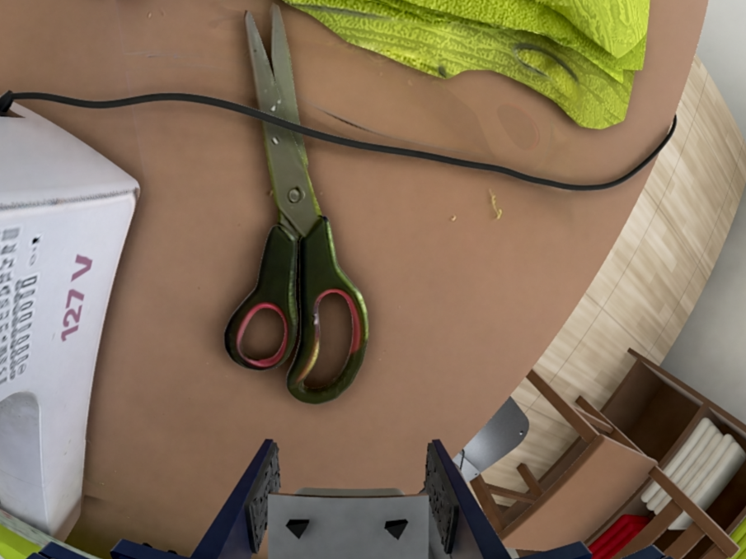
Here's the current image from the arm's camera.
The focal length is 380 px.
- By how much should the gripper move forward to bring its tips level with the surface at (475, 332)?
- 8.8 centimeters.
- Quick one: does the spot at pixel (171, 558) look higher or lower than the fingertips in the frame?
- Lower.
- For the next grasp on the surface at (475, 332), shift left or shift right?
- Right.
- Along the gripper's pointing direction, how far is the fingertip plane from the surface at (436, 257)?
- 7.2 centimeters.
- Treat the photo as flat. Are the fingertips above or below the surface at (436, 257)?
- Below.
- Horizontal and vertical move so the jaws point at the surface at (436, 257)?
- 5.1 centimeters right, 9.7 centimeters up.
